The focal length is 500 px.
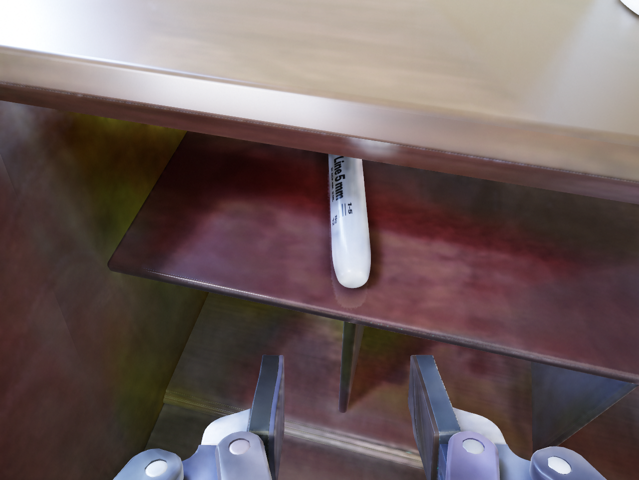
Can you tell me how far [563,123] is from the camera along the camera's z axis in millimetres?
117

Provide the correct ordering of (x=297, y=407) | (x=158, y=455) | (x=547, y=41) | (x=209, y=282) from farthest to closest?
(x=297, y=407), (x=209, y=282), (x=547, y=41), (x=158, y=455)

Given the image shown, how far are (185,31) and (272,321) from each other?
251 millimetres

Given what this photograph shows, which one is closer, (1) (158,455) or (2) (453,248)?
(1) (158,455)

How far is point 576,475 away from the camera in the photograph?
11.2cm

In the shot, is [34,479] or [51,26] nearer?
[51,26]

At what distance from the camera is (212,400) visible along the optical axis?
0.328 metres

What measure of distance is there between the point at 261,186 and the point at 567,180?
6.69 inches

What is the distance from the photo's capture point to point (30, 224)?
0.183 m

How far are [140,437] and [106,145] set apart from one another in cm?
18.9

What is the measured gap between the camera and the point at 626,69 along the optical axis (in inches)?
5.09

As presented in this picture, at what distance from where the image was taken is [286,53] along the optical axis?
0.443 feet

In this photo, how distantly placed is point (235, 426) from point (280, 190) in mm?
151

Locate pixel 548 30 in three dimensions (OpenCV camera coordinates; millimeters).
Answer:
(65, -60, 141)

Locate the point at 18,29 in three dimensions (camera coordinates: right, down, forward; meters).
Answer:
(-0.087, -0.061, 0.144)

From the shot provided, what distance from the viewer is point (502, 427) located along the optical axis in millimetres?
316

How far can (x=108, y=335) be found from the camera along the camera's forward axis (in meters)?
0.250
